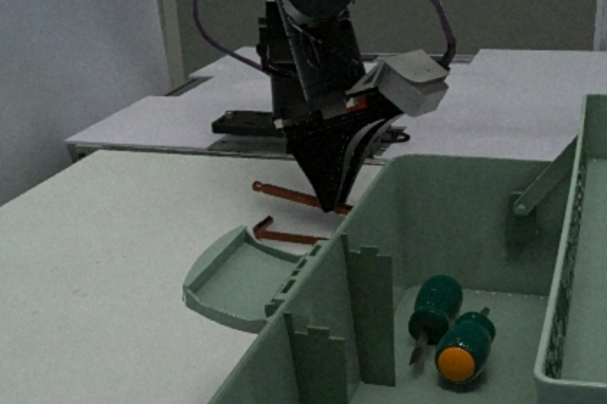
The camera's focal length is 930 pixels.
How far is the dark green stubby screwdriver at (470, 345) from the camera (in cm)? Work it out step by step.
Real size: about 3.0 cm
Edge pixels: (448, 329), (487, 358)
Size in pixels = sqrt((487 - 448)^2 + (358 - 329)^2) = 49 px
Depth = focal length * real size / size in pixels = 930 * 3.0 / 49 = 56.9 cm
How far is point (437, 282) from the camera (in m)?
0.654
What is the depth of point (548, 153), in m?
1.024
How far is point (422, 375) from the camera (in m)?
0.606
